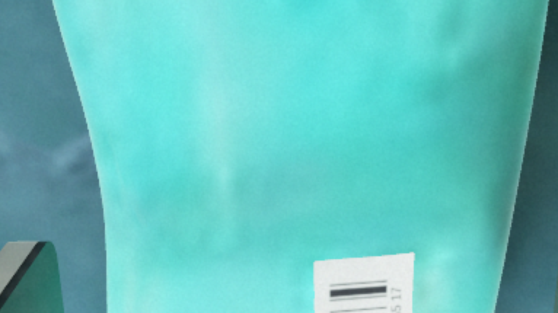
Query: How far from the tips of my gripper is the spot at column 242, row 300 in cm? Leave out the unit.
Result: 3.0
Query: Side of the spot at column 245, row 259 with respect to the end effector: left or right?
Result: left
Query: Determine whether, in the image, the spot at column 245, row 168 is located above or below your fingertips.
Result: above
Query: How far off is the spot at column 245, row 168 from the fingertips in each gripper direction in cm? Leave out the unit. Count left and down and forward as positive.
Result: [+1.1, -1.7, +1.0]
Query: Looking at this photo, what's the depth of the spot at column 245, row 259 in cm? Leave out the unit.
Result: 17.2
